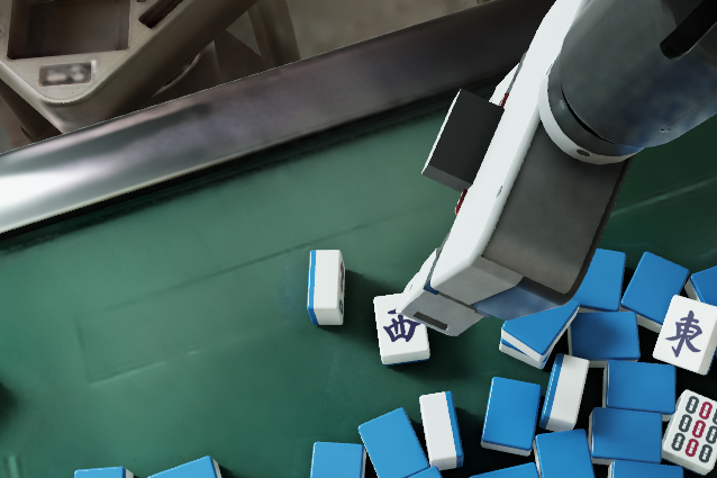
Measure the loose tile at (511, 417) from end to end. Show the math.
Real size ≈ 4.8 cm
Edge pixels: (505, 452), (518, 381)
Size in pixels = √((518 − 505)² + (452 − 381)²) = 72 px
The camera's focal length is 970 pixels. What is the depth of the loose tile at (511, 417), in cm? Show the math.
Distance from the camera = focal length × real size ÷ size in pixels = 970 × 4.8 ÷ 72 = 64.7 cm
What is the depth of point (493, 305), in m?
0.420
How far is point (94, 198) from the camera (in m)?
0.742
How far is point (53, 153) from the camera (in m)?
0.762
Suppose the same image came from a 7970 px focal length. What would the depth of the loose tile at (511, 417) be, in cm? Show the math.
Distance from the camera = focal length × real size ÷ size in pixels = 7970 × 4.8 ÷ 72 = 531.3 cm
